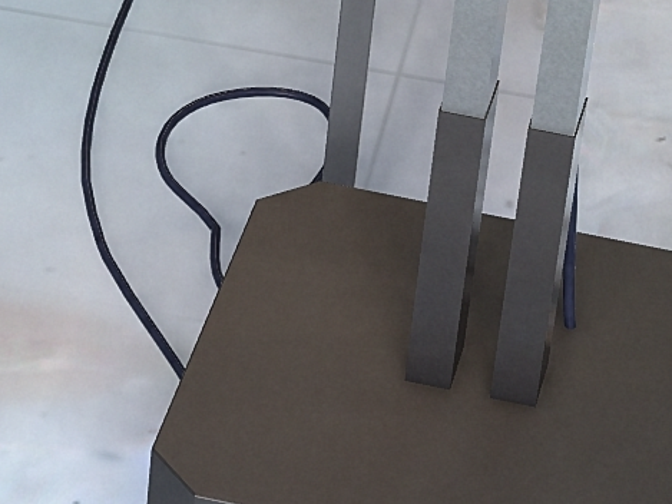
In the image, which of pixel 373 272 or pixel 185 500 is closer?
pixel 185 500

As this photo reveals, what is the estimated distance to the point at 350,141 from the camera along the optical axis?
16.212 ft

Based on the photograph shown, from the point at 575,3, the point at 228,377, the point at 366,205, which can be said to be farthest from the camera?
the point at 366,205

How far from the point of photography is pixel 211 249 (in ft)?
16.41

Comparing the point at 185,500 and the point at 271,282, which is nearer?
the point at 185,500

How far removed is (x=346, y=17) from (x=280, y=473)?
0.77 metres

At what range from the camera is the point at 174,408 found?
4.33 m

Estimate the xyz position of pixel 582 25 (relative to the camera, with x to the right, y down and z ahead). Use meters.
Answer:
(0.248, -0.229, 4.118)

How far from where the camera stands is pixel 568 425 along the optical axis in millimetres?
4373

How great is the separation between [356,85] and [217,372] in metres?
0.62

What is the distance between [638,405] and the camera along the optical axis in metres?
4.41

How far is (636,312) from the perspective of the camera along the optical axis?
455.3 cm

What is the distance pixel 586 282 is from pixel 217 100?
0.85 m

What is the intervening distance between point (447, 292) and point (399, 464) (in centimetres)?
19.2

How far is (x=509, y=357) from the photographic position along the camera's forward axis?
14.320ft

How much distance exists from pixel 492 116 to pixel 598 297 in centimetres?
38.4

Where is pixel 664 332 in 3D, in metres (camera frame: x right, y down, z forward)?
(0.363, 0.090, 4.526)

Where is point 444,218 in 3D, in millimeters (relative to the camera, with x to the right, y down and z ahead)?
(114, -35, 4283)

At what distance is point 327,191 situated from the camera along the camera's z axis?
15.394 feet

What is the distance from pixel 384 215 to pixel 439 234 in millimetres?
372

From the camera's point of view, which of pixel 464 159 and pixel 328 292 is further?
pixel 328 292

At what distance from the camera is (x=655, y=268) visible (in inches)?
182.11

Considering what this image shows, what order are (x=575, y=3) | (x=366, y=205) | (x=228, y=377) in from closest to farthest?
1. (x=575, y=3)
2. (x=228, y=377)
3. (x=366, y=205)
